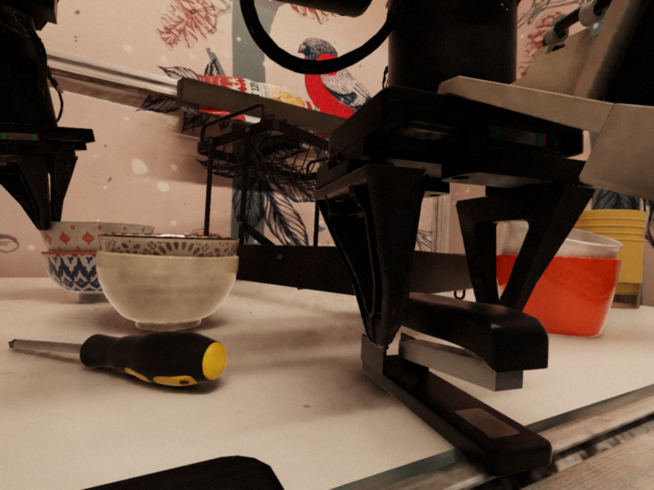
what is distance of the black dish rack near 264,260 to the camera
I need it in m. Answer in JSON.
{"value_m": 0.454}
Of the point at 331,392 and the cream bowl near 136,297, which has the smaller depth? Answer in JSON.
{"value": "point at 331,392"}
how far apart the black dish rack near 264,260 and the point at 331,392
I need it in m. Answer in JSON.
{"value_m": 0.295}
